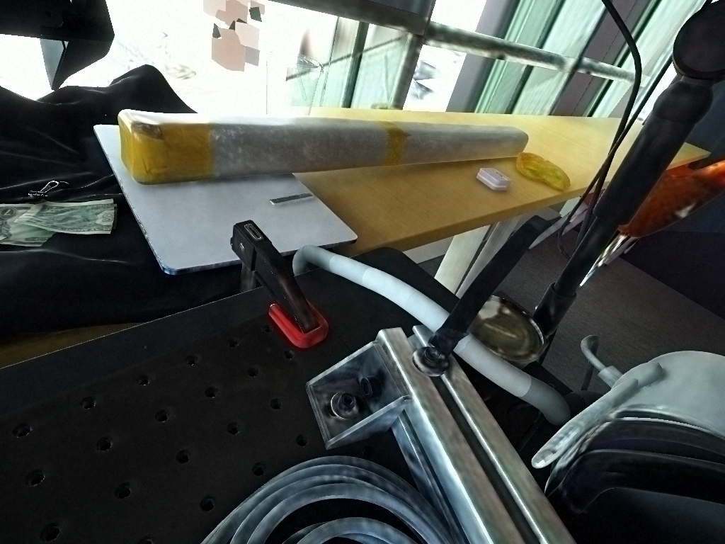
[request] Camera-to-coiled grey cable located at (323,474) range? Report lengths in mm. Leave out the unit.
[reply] 174
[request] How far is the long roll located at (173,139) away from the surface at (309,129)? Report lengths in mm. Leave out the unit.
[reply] 166
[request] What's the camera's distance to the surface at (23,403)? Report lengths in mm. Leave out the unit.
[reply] 190
